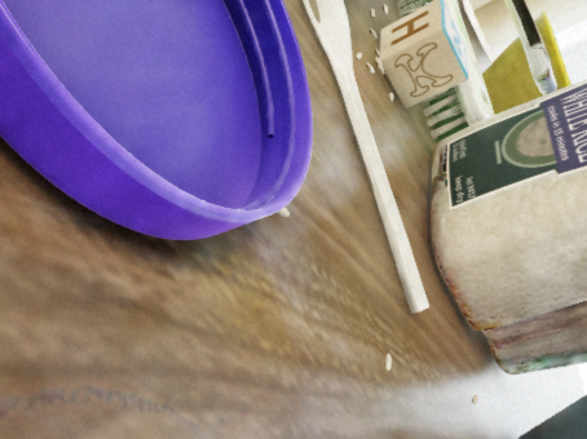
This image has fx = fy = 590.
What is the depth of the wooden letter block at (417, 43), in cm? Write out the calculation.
Actual size ≈ 4.1 cm
Edge pixels: (404, 17), (441, 91)
Apparent size = sqrt((441 - 404)^2 + (91 - 17)^2) = 83 px
Distance from the camera = focal length * actual size / apparent size = 590 * 4.1 / 83 = 29.1 cm
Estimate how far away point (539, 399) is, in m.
0.36
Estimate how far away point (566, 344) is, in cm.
27.2
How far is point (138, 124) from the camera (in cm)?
11.0
